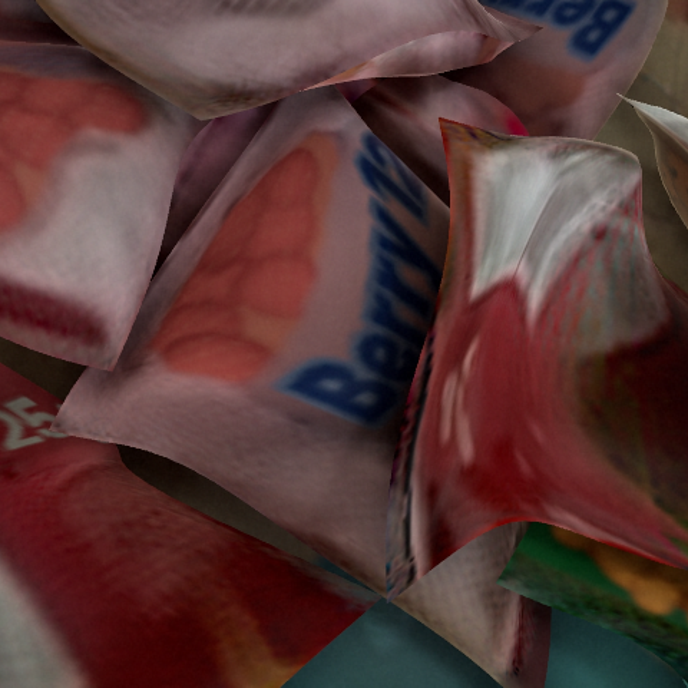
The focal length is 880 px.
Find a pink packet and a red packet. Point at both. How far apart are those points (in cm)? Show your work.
Pink packet: pixel (58, 161), depth ≈ 15.9 cm
Red packet: pixel (521, 338), depth ≈ 16.1 cm
Difference in the image plane ≈ 9.0 cm
Depth difference = 16.1 - 15.9 = 0.2 cm
Distance = √(difference in the image plane² + depth difference²) = √(9.0² + 0.2²) = 9.0 cm
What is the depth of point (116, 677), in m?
0.145
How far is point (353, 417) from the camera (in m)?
0.163
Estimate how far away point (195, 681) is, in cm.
15.2
